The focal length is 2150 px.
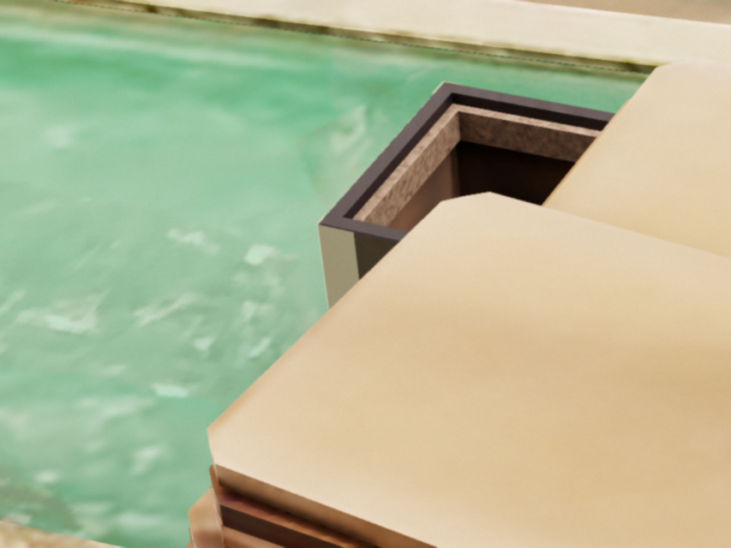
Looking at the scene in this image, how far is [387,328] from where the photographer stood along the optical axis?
39.3 centimetres

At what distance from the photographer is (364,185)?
81.8cm

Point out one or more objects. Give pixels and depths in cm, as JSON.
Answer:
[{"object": "brown panel", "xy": [236, 509], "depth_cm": 36.4}]

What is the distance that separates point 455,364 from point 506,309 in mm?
18

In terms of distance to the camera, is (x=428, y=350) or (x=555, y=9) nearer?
(x=428, y=350)

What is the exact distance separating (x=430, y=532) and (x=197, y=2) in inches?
35.29

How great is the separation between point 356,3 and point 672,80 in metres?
0.725

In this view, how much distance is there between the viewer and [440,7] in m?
1.184

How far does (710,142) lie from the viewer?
0.461 metres

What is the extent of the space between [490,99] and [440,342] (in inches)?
18.92

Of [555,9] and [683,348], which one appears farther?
[555,9]

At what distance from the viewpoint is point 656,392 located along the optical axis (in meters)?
0.371

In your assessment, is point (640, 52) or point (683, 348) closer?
point (683, 348)

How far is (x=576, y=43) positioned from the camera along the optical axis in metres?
1.138

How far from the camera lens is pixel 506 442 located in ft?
1.193

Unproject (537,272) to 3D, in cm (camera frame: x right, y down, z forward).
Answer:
(3.2, 0.0, 40.2)

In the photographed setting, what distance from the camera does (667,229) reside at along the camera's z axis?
0.437m

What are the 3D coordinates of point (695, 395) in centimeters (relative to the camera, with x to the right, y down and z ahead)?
(5.7, 2.1, 36.9)
